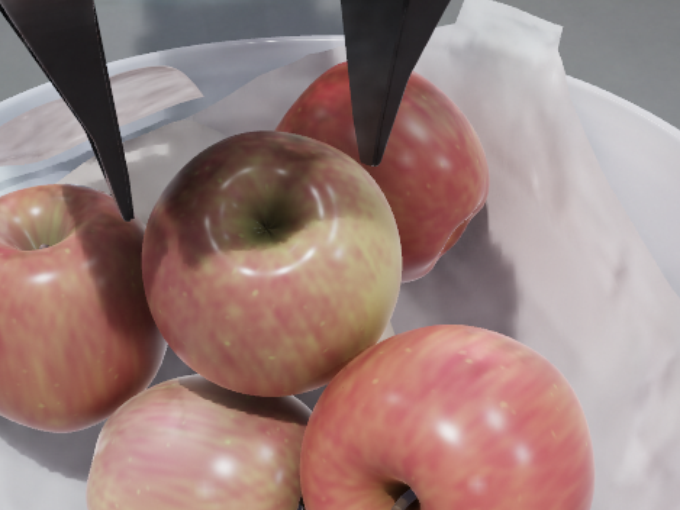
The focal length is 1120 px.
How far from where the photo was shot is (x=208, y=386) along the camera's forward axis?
34.9 cm

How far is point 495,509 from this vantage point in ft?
0.946

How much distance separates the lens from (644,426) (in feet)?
1.143

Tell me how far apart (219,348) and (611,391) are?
0.138 meters

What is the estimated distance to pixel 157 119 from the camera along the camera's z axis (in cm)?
43.9

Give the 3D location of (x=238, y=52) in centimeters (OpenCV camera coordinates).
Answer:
(-4.0, -8.0, 44.3)

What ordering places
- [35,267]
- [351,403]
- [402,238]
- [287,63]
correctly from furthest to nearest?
[287,63], [402,238], [35,267], [351,403]

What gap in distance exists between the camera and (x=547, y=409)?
30.4cm

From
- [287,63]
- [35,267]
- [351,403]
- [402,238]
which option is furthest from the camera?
[287,63]

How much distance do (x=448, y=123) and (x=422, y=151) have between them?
17 mm

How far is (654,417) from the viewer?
34.6cm

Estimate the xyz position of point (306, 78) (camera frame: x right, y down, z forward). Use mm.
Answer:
(-13, -70, 444)

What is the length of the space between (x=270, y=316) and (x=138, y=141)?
155 mm

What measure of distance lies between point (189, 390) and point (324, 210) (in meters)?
0.081

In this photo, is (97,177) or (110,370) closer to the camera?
(110,370)

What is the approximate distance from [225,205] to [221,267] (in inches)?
0.72

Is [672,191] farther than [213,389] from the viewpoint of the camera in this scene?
Yes

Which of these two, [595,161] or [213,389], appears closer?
[213,389]

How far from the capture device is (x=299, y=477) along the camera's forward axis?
0.335m

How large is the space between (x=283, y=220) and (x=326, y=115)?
0.237 ft

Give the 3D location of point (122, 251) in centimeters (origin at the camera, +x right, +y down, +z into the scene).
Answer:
(-6.7, -0.1, 34.1)

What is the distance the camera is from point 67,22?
0.250 m

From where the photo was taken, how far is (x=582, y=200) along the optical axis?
400mm
